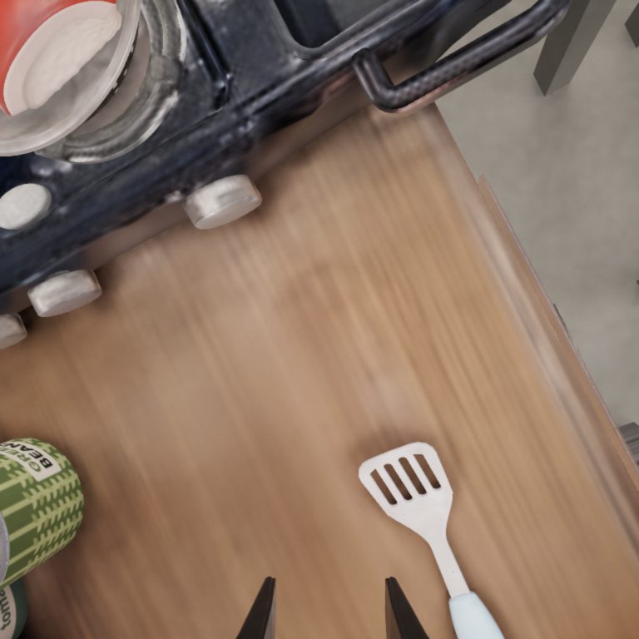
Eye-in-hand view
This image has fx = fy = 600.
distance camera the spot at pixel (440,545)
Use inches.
10.3 in
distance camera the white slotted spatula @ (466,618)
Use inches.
10.1 in
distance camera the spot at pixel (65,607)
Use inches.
12.3 in
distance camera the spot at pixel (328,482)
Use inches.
10.9 in
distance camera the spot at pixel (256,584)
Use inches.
11.3 in
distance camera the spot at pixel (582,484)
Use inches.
9.9 in
